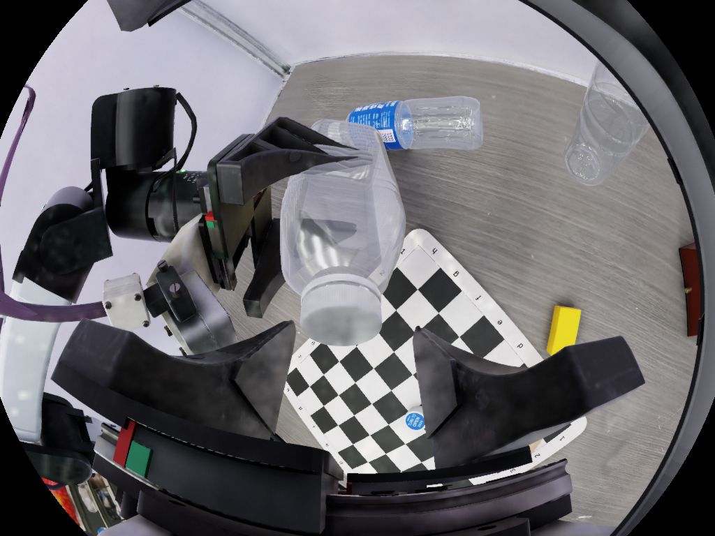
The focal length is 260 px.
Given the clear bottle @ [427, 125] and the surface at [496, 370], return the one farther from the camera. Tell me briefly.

The clear bottle @ [427, 125] is farther.

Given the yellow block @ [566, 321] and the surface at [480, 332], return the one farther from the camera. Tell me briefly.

The surface at [480, 332] is further away.

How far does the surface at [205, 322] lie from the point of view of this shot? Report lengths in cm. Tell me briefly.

I'd estimate 9.8 centimeters.

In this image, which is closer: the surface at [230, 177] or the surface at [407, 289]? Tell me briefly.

It's the surface at [230, 177].

